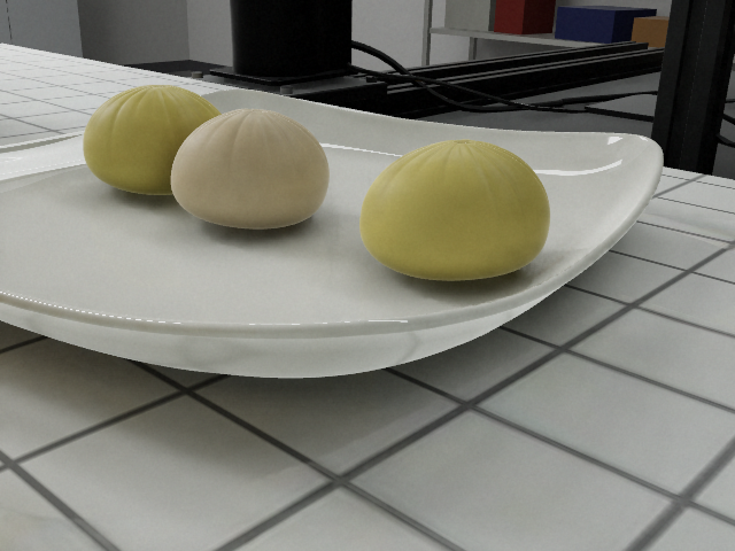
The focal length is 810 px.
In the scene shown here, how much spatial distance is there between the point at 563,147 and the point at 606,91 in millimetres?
606

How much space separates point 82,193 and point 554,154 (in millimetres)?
187

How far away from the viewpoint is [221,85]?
0.605 m

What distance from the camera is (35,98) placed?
0.532 metres

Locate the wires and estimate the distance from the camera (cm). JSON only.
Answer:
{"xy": [570, 100], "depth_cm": 78.5}

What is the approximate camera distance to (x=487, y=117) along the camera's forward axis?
71.9cm

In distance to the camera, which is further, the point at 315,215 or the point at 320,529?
the point at 315,215

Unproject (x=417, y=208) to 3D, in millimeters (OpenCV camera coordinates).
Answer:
(13, -18, 213)

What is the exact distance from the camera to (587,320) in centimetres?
22.1

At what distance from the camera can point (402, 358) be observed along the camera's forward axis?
16.9 cm

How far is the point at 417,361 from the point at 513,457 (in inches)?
1.71

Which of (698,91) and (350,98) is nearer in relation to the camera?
(698,91)

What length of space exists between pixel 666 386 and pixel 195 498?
4.34 inches

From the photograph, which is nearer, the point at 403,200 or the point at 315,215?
the point at 403,200

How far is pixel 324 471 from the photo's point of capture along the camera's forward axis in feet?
0.499

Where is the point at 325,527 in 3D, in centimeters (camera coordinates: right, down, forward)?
(-0.7, 4.3, 13.7)

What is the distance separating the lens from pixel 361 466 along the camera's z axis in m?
0.154

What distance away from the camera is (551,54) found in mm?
1008
